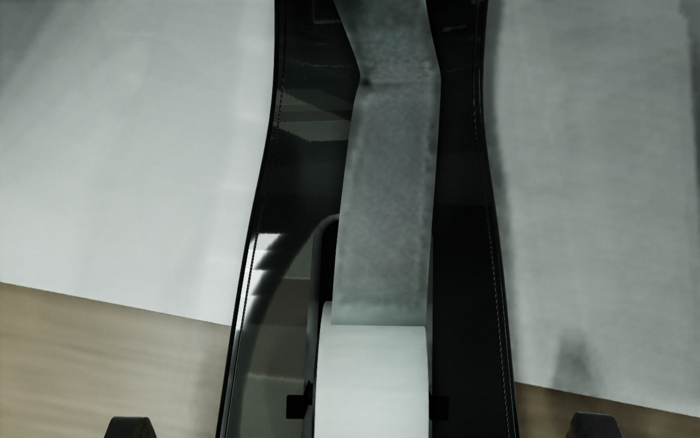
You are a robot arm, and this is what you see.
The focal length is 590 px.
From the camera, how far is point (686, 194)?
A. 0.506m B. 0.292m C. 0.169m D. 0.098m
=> C
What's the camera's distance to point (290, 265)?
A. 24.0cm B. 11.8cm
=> B
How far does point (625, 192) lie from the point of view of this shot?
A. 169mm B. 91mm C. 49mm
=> A
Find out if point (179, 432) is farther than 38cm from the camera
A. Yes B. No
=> B
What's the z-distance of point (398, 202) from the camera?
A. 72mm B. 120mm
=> B
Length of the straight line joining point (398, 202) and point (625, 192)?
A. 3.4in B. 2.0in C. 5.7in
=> A
